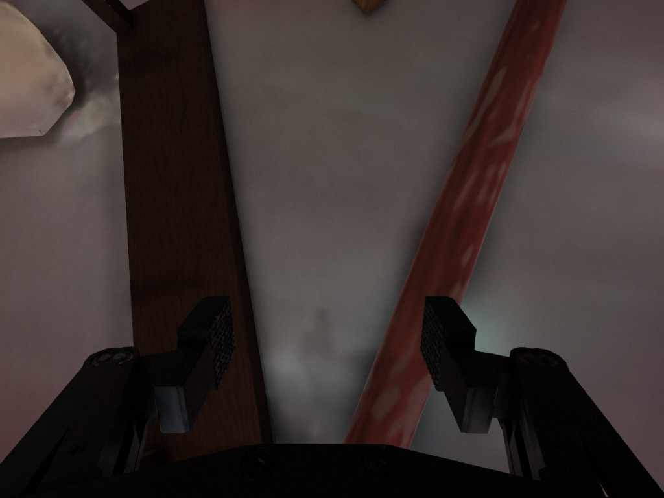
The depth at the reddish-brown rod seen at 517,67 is 0.197 meters.
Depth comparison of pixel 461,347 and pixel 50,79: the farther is pixel 50,79.
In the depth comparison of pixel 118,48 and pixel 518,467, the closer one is pixel 518,467.
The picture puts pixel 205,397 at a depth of 0.080 meters.
